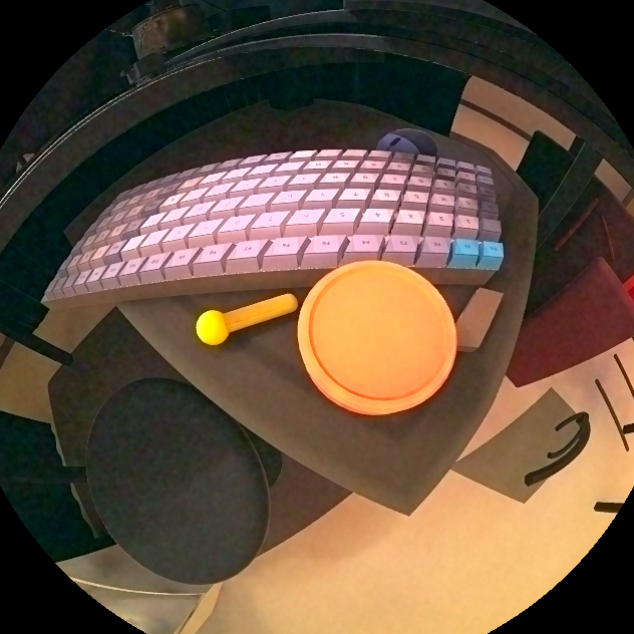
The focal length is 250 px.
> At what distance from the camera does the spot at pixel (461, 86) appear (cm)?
15.4 centimeters
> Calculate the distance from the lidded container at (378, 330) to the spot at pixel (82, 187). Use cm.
103.4 centimeters
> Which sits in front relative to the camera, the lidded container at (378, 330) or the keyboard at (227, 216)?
the lidded container
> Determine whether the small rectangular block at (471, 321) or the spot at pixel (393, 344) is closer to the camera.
the spot at pixel (393, 344)
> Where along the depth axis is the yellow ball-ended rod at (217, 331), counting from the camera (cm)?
10.8 centimeters
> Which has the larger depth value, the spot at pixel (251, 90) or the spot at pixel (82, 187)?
the spot at pixel (82, 187)
